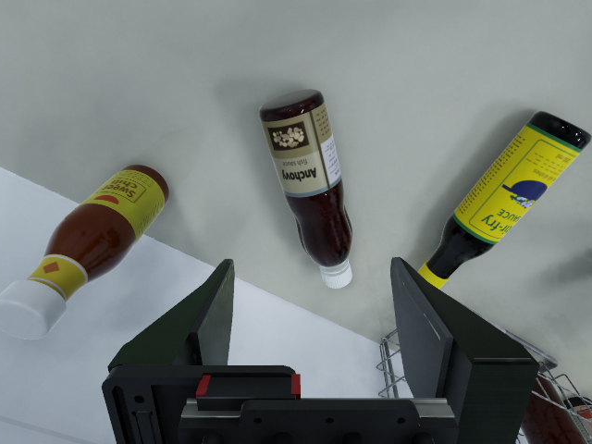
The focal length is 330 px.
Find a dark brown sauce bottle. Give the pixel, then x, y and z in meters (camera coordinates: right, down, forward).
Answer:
(313, 185), at (0.014, -0.029, 0.262)

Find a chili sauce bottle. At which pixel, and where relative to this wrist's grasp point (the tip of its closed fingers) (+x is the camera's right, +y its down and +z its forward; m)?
(105, 225), offset (-0.146, -0.030, 0.052)

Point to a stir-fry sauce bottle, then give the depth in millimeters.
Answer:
(507,174), 267 millimeters

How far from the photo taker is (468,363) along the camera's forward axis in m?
0.109

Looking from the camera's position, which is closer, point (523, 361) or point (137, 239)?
point (523, 361)

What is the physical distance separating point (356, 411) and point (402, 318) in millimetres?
82

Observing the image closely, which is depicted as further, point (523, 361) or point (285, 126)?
point (285, 126)

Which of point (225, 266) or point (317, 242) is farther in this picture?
point (317, 242)

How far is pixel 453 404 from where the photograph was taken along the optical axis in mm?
120

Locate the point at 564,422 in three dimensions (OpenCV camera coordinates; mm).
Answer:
(304, 226, 372)

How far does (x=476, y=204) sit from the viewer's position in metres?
0.286

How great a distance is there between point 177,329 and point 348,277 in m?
0.232

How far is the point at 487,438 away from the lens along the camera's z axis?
4.67 inches

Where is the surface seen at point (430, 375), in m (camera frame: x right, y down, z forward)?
(0.054, 0.062, 0.133)

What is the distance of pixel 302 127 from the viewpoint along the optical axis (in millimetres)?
238

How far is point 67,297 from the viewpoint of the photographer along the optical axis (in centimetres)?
20.9

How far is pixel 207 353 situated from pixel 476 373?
3.88 inches

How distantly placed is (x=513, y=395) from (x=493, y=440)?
0.022m

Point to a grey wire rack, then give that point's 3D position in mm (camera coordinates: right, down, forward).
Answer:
[555, 363], at (341, 186, 432)

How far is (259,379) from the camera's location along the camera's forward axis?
4.04 inches

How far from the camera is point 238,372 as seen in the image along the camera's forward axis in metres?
0.103
